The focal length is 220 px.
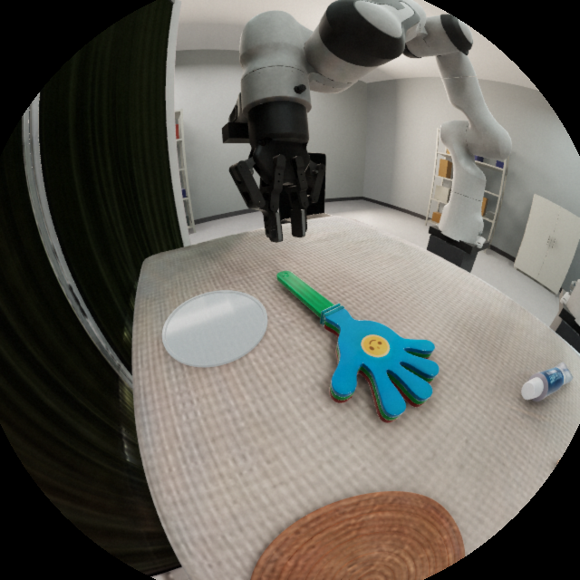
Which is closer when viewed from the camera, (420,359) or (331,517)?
(331,517)

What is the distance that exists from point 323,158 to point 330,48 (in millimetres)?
1440

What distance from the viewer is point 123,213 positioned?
43.3cm

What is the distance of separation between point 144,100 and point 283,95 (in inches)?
23.46

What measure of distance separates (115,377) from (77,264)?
27.2 cm

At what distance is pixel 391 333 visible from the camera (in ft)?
0.755

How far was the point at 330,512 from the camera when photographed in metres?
0.097

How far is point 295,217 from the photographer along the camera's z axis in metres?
0.281

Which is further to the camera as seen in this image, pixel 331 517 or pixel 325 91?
pixel 325 91

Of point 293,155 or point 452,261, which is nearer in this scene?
point 293,155

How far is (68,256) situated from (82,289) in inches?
3.00

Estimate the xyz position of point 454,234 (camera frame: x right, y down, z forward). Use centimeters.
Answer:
(49.8, -16.9, 52.2)

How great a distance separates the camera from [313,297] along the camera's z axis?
0.978 feet

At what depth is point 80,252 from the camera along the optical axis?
30.1 centimetres

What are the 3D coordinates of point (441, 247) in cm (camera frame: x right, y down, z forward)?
(48.2, -13.4, 57.5)

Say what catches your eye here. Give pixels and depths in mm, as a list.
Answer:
- flat round disc [238,319]: 282 mm

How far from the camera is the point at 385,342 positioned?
21.9 cm

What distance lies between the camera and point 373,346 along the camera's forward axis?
0.215m
